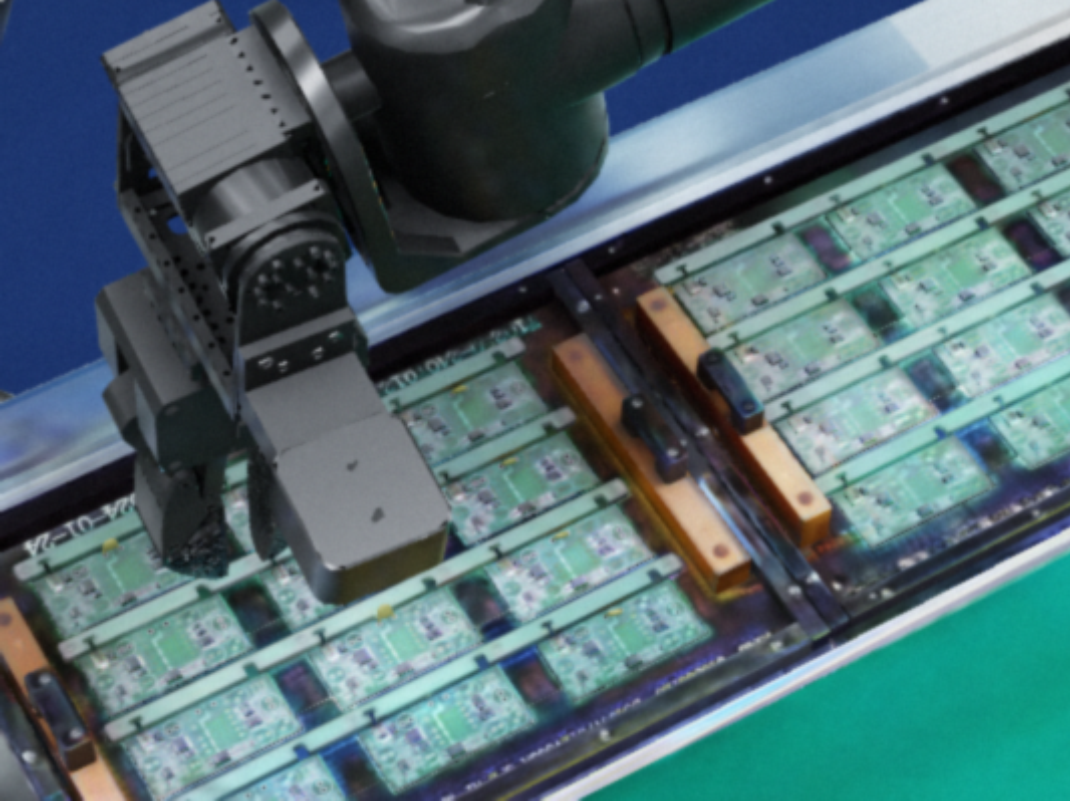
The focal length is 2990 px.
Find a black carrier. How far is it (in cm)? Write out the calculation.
Location: (537, 310)
Edges: (20, 770), (706, 461)
Size in the image = √((706 − 20)² + (770 − 461)²) = 752 px
Actual size ≈ 31.8 cm
Depth = focal length × actual size ÷ size in the image = 2990 × 31.8 ÷ 752 = 126.4 cm
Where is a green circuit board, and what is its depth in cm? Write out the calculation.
Location: (428, 727)
Edges: (375, 764), (515, 693)
Size in the image = √((515 − 375)² + (764 − 693)²) = 157 px
Actual size ≈ 6.6 cm
Depth = focal length × actual size ÷ size in the image = 2990 × 6.6 ÷ 157 = 125.7 cm
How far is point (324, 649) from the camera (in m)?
1.26
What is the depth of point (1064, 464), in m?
1.33
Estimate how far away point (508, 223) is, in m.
1.00
